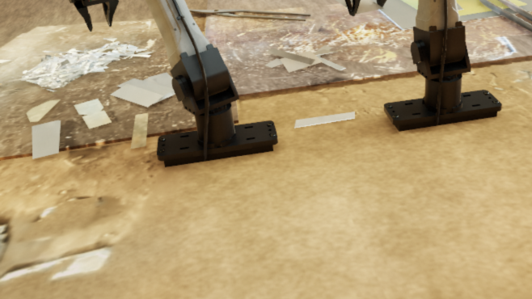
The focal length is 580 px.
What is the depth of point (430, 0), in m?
0.954
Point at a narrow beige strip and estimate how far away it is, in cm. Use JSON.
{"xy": [138, 132], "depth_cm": 105.2}
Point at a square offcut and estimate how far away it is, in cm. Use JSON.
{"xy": [288, 65], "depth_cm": 127.0}
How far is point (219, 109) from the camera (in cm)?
94.3
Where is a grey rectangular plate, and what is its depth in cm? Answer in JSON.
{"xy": [49, 146], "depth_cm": 102.5}
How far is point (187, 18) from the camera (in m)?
0.937
